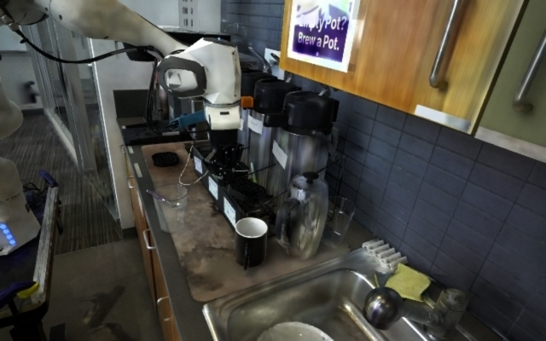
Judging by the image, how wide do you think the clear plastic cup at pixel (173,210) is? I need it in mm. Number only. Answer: 76
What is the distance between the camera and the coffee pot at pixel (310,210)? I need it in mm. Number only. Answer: 739
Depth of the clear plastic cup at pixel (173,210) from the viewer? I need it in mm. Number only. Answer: 824
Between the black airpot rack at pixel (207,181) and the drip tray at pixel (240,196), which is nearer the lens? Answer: drip tray
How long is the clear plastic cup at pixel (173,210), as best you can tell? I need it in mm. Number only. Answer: 138
